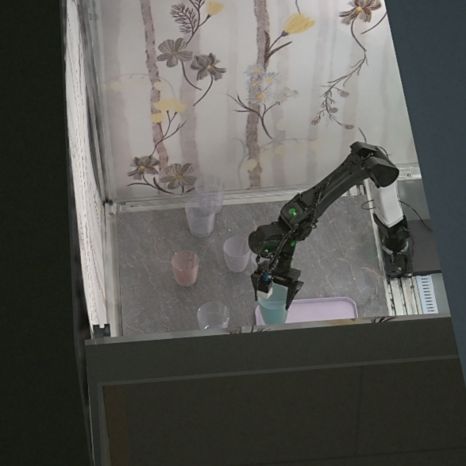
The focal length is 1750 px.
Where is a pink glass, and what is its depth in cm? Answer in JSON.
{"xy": [188, 259], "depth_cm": 469.9}
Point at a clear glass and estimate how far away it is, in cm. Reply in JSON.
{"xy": [200, 214], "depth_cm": 482.8}
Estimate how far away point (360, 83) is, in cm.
470.4
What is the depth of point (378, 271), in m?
4.731
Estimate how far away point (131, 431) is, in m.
3.497
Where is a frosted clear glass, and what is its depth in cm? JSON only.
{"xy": [241, 256], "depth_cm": 474.9}
